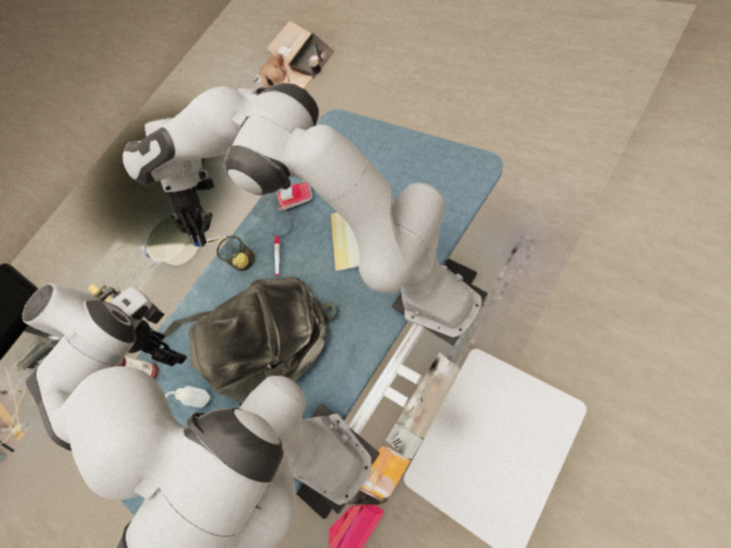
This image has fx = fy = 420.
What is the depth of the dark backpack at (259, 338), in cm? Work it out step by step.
Real span ≈ 44.3 cm
Edge pixels: (196, 370), (332, 302)
Span in the image = sqrt((332 - 196)^2 + (370 - 302)^2) = 152 px
Distance from the camera = focal length * real span / span in the image = 420 * 44.3 / 152 = 122.4 cm
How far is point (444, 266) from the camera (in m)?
1.136
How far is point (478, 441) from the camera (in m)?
1.524
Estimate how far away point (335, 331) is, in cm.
123.7
